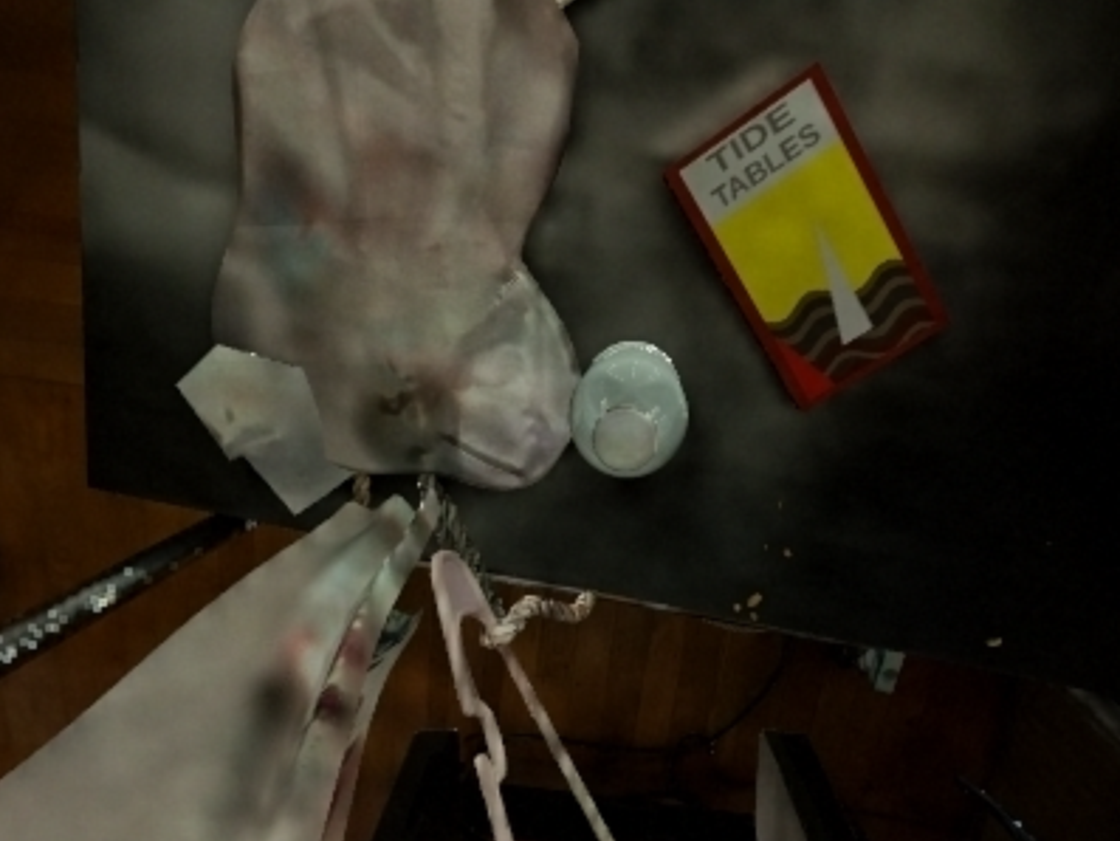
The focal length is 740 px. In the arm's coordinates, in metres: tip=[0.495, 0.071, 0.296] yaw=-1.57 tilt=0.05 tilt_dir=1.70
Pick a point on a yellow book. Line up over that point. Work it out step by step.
Yellow book: at (760, 187)
Where the gripper would land: (628, 466)
Error right in the picture ≈ 0.078 m
Error up in the picture ≈ 0.142 m
Picture right, in the arm's axes = (cos(yaw), sin(yaw)) = (cos(-1.57), sin(-1.57)) = (0.001, -1.000)
Picture up, in the arm's axes = (-sin(yaw), cos(yaw)) = (1.000, 0.001)
Move = error right × picture right + error up × picture up = 0.078 × (0.001, -1.000) + 0.142 × (1.000, 0.001) = (0.142, -0.078) m
Goal = tip + move = (0.495, 0.071) + (0.142, -0.078) = (0.637, -0.007) m
Distance to move = √(0.142² + (-0.078)²) = 0.162 m
Lined up to begin with (within 0.02 m)? 0.162 ≥ 0.02, so no
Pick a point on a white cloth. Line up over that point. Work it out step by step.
White cloth: at (430, 148)
Where the gripper would land: (628, 466)
Error right in the picture ≈ -0.122 m
Error up in the picture ≈ 0.162 m
Picture right, in the arm's axes = (cos(yaw), sin(yaw)) = (cos(-1.57), sin(-1.57)) = (0.001, -1.000)
Picture up, in the arm's axes = (-sin(yaw), cos(yaw)) = (1.000, 0.001)
Move = error right × picture right + error up × picture up = -0.122 × (0.001, -1.000) + 0.162 × (1.000, 0.001) = (0.162, 0.122) m
Goal = tip + move = (0.495, 0.071) + (0.162, 0.122) = (0.657, 0.193) m
Distance to move = √(0.162² + 0.122²) = 0.203 m
Lined up to begin with (within 0.02 m)? 0.203 ≥ 0.02, so no
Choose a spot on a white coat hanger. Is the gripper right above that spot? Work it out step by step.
White coat hanger: at (455, 596)
Where the gripper would land: (628, 466)
Error right in the picture ≈ -0.089 m
Error up in the picture ≈ -0.073 m
Picture right, in the arm's axes = (cos(yaw), sin(yaw)) = (cos(-1.57), sin(-1.57)) = (0.001, -1.000)
Picture up, in the arm's axes = (-sin(yaw), cos(yaw)) = (1.000, 0.001)
Move = error right × picture right + error up × picture up = -0.089 × (0.001, -1.000) + (-0.073) × (1.000, 0.001) = (-0.073, 0.089) m
Goal = tip + move = (0.495, 0.071) + (-0.073, 0.089) = (0.422, 0.160) m
Distance to move = √((-0.073)² + 0.089²) = 0.115 m
Lined up (within 0.02 m)? 0.115 ≥ 0.02, so no
